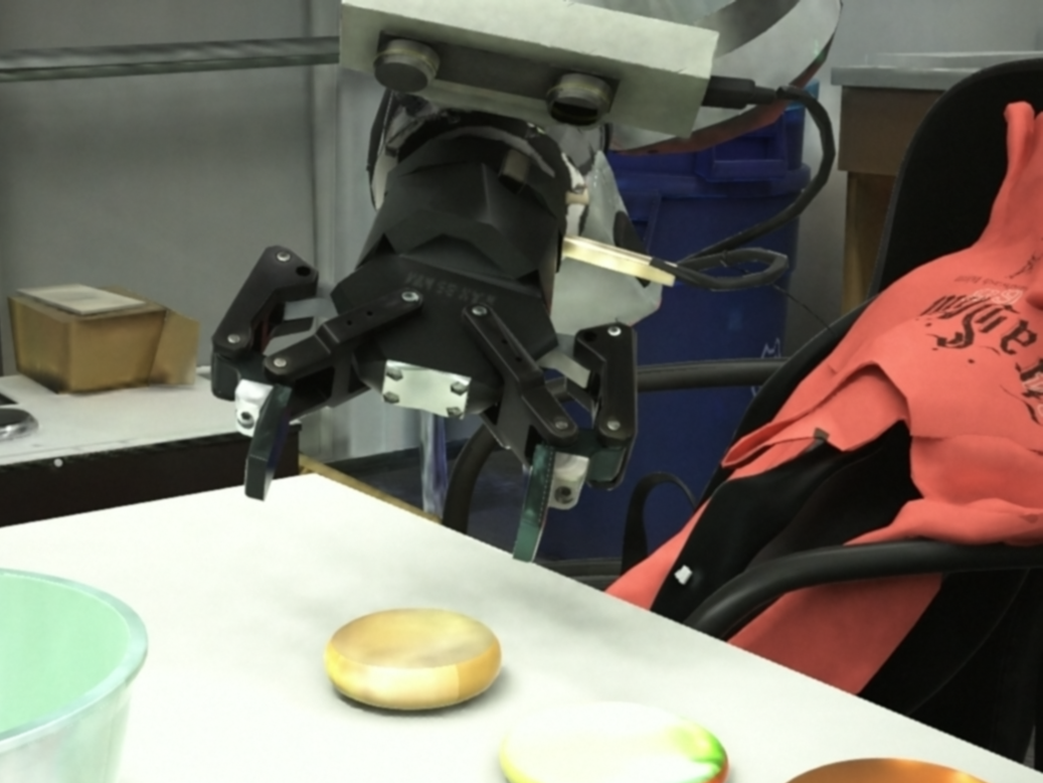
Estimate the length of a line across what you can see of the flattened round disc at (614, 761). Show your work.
True size ≈ 6.9 cm
Edge pixels: (501, 761), (728, 761)
Apparent size = 728 - 501 = 227 px
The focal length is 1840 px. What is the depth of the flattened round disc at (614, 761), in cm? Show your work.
Depth = focal length · true size / apparent size = 1840 · 6.9 / 227 = 55.9 cm
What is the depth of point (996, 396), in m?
1.216
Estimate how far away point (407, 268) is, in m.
0.680
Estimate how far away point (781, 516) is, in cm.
123.6
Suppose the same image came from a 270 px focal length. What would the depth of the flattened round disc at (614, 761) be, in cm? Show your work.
Depth = focal length · true size / apparent size = 270 · 6.9 / 227 = 8.2 cm
